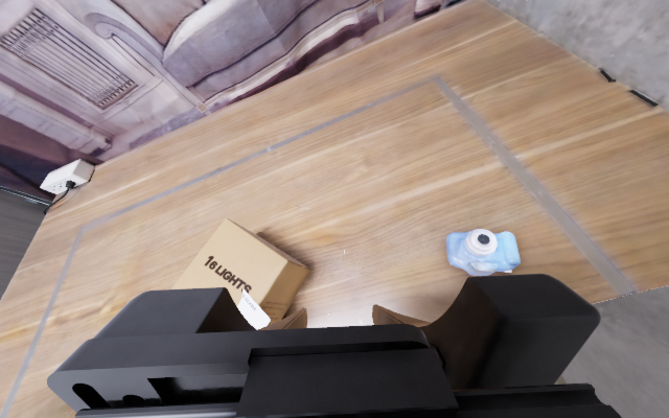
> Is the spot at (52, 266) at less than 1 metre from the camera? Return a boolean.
true
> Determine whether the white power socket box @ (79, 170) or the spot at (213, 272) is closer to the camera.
the spot at (213, 272)
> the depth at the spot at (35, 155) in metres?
0.703 metres
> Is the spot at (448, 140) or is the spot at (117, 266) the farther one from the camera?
the spot at (117, 266)
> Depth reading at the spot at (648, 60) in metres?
0.339 metres
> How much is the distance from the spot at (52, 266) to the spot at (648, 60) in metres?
1.331 metres
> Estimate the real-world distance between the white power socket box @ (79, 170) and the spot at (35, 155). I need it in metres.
0.132 metres
